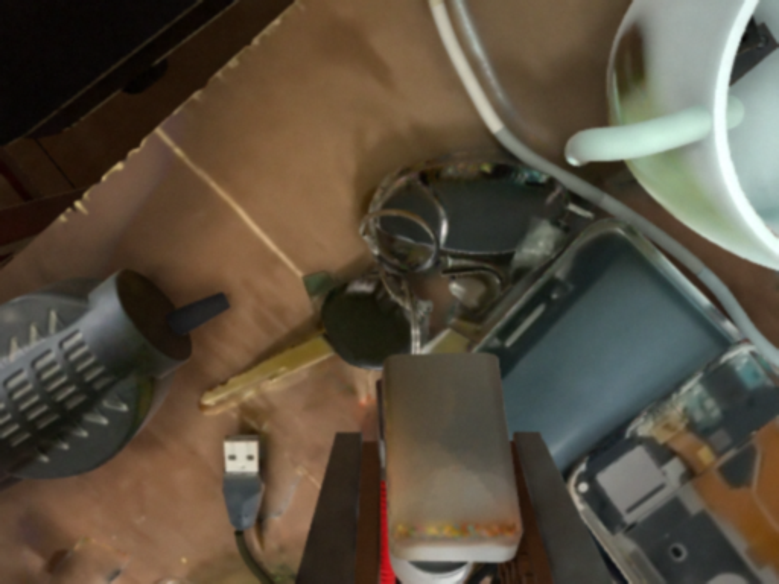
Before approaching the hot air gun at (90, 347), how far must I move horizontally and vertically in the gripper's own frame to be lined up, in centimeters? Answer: The alignment correction needed for the hot air gun at (90, 347) in the gripper's frame is 9.6 cm to the left and 2.0 cm down.
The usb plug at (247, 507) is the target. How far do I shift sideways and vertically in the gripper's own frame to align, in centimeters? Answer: Go 5.8 cm to the left and 9.1 cm down.
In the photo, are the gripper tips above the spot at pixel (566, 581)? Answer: Yes.
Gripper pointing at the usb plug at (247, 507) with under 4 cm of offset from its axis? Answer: No.
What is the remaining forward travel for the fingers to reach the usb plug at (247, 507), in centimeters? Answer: 11.6 cm in the pointing direction.
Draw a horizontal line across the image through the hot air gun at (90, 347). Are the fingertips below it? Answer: Yes.
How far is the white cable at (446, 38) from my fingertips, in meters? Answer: About 0.150 m from the white cable at (446, 38).
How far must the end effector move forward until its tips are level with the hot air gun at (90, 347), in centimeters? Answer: Looks like 9.7 cm.
